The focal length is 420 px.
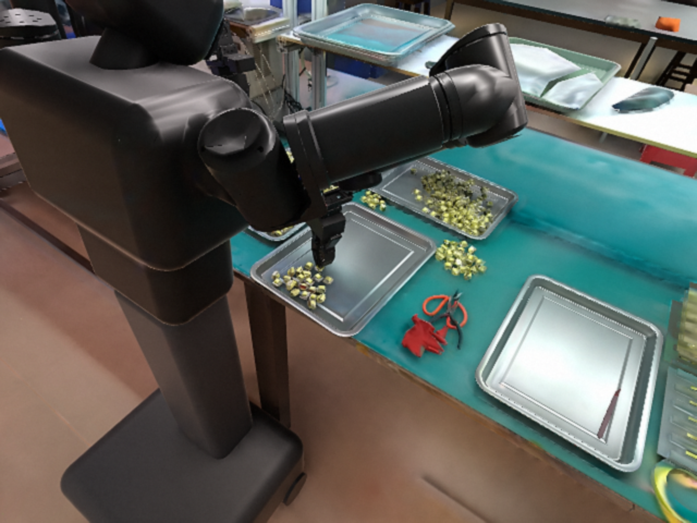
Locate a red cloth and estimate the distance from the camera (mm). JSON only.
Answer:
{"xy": [425, 340], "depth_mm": 823}

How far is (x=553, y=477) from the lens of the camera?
4.509ft

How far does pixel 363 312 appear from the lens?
2.923ft

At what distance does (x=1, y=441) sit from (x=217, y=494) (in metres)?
0.834

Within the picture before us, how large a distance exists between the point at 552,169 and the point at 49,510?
1.841m

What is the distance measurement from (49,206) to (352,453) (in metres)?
1.996

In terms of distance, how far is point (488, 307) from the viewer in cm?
92.4

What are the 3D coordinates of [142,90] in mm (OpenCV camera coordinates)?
(-230, -190, 472)

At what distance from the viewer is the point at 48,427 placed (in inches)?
54.64

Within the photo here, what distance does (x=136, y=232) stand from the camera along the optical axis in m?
0.514

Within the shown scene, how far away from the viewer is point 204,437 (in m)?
1.030

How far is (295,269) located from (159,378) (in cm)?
39.1

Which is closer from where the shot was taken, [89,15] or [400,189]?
[89,15]

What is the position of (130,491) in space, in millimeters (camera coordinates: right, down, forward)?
(-538, 567, 1041)

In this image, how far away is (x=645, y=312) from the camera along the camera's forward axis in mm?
944

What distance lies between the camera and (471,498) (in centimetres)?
131.3

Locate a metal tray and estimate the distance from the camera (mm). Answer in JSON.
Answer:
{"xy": [547, 380], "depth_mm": 796}

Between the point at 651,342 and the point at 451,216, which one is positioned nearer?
the point at 651,342

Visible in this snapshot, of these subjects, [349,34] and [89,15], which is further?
[349,34]
